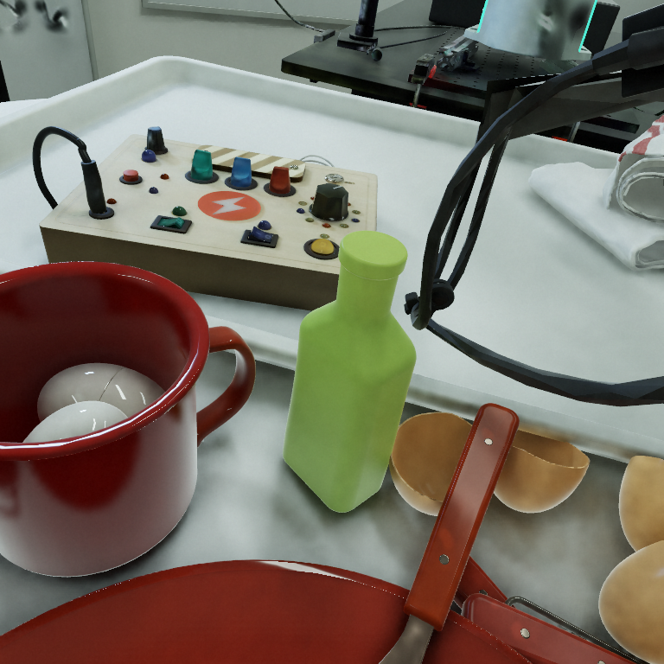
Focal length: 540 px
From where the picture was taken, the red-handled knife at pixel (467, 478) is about 202 mm away.
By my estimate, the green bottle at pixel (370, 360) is 174 mm from the camera.
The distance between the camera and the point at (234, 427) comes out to 256 mm.
